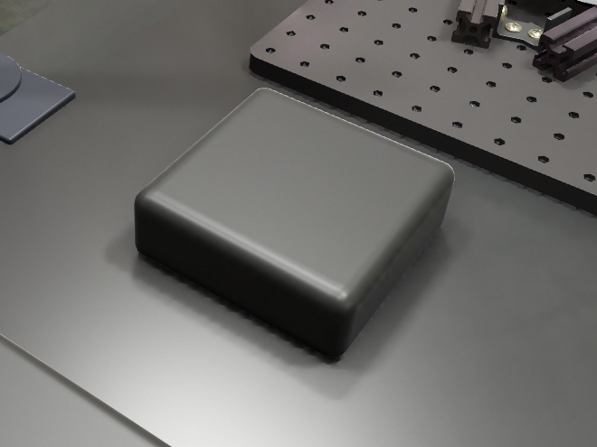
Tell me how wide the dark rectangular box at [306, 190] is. I'd say 12.2 cm.
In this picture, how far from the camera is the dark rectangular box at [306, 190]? Around 46.3 cm.
